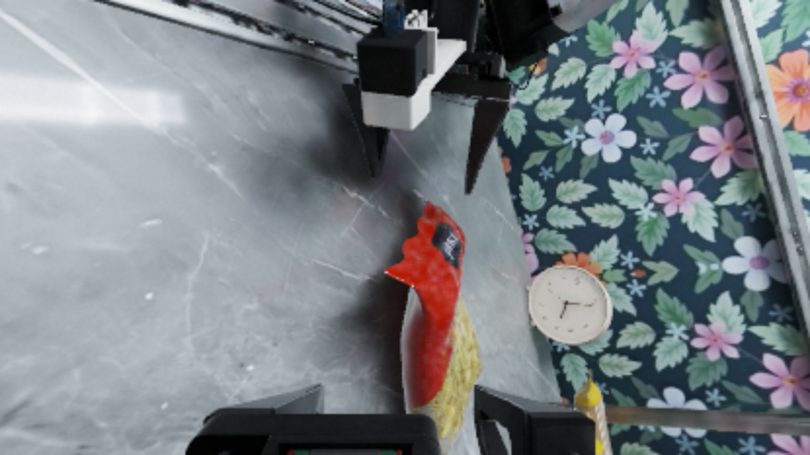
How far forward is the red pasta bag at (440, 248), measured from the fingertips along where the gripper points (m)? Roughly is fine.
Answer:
About 0.10 metres
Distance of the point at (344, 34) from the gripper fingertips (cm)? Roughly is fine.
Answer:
About 30 centimetres
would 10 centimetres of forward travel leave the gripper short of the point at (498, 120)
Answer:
No
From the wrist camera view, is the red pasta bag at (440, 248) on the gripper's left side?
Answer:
No
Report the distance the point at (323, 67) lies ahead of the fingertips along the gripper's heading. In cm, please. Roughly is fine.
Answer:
About 13 centimetres
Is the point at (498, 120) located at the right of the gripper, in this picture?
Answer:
Yes
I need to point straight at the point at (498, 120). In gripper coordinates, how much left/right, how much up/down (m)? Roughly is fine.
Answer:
Right: 0.07 metres, up: 0.15 metres
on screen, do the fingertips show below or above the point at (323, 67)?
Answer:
Below
